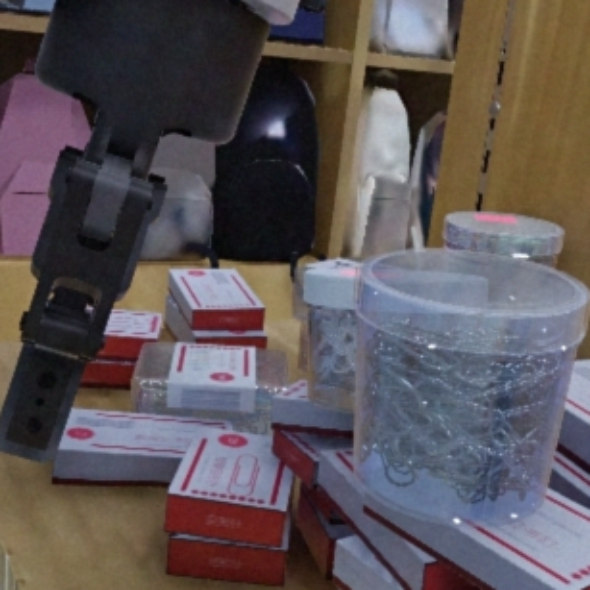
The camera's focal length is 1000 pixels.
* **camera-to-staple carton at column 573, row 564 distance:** 0.8 ft
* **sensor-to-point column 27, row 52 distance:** 7.0 ft
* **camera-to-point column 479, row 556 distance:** 0.8 ft
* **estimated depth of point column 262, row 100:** 6.8 ft
